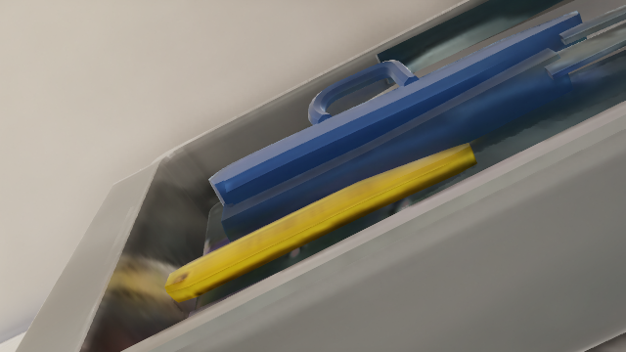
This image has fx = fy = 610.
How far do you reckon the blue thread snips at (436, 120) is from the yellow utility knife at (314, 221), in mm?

39

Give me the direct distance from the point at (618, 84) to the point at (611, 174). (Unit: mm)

62

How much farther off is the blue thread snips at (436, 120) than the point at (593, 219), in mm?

51

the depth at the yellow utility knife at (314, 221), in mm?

139

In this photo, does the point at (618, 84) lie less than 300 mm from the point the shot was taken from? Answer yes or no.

Yes

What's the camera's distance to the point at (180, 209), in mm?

183

